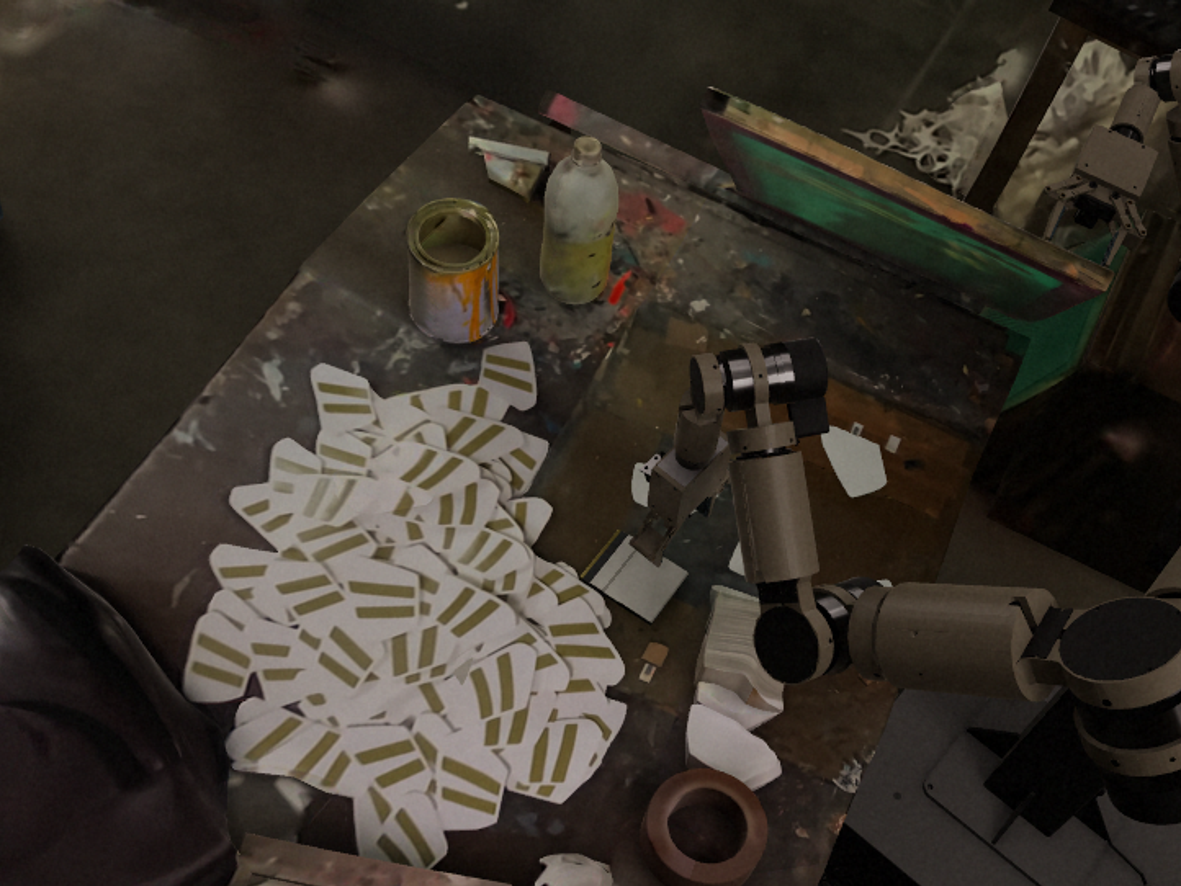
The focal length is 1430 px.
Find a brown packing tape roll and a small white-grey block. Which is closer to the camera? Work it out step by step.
Brown packing tape roll: at (682, 867), depth ~ 137.1 cm
Small white-grey block: at (643, 592), depth ~ 158.0 cm
Depths: 137.1 < 158.0
Answer: brown packing tape roll
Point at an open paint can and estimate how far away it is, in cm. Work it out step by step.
Position in the image: (440, 309)
Edges: (452, 198), (452, 342)
Span in pixels = 342 - 198 = 144 px
Actual span ~ 17.3 cm
Depth = focal length * actual span / span in pixels = 1430 * 17.3 / 144 = 171.8 cm
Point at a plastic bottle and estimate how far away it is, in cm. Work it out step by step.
Position in the image: (566, 237)
Edges: (545, 225), (614, 230)
Span in pixels = sqrt((614 - 545)**2 + (230 - 225)**2) = 69 px
Actual span ~ 8.4 cm
Depth = focal length * actual span / span in pixels = 1430 * 8.4 / 69 = 174.1 cm
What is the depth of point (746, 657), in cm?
149.2
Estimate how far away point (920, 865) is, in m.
2.04
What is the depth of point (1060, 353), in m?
2.42
